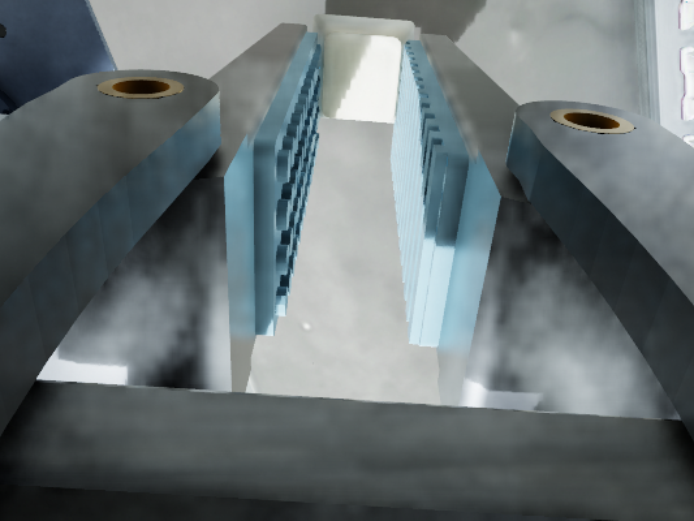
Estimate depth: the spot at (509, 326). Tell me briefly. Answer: Around 4.8 cm.
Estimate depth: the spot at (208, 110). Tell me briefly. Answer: Around 4.3 cm.
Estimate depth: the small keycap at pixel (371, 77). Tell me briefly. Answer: Around 10.5 cm.
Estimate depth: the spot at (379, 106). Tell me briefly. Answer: Around 10.8 cm.
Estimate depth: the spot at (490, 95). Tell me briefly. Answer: Around 7.2 cm.
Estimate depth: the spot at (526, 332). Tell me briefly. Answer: Around 4.8 cm.
